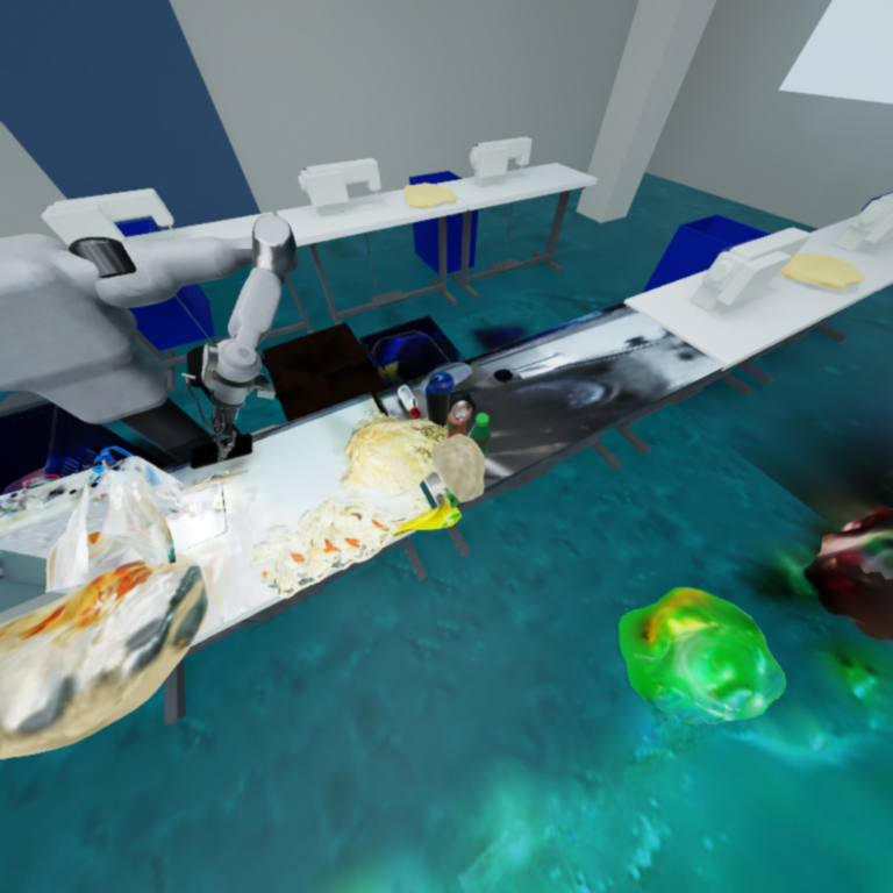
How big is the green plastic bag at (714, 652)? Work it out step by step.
Actual size ≈ 48.1 cm
Edge pixels: (638, 692), (760, 629)
Size in pixels = √((760 - 638)² + (692 - 629)²) = 137 px
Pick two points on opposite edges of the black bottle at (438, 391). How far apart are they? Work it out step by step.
Actual size ≈ 15.6 cm
Edge pixels: (433, 424), (442, 372)
Size in pixels = √((442 - 433)² + (424 - 372)²) = 53 px
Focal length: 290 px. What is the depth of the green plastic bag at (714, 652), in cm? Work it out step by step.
Depth = focal length · actual size / size in pixels = 290 · 48.1 / 137 = 101.8 cm
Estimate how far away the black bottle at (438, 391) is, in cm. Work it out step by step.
Depth = focal length · actual size / size in pixels = 290 · 15.6 / 53 = 85.4 cm
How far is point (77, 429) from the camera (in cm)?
112.1
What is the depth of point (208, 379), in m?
0.659
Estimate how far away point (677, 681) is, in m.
1.006
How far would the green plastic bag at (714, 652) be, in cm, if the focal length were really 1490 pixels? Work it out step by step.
Depth = focal length · actual size / size in pixels = 1490 · 48.1 / 137 = 523.1 cm
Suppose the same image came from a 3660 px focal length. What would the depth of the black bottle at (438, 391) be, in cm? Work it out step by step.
Depth = focal length · actual size / size in pixels = 3660 · 15.6 / 53 = 1077.3 cm
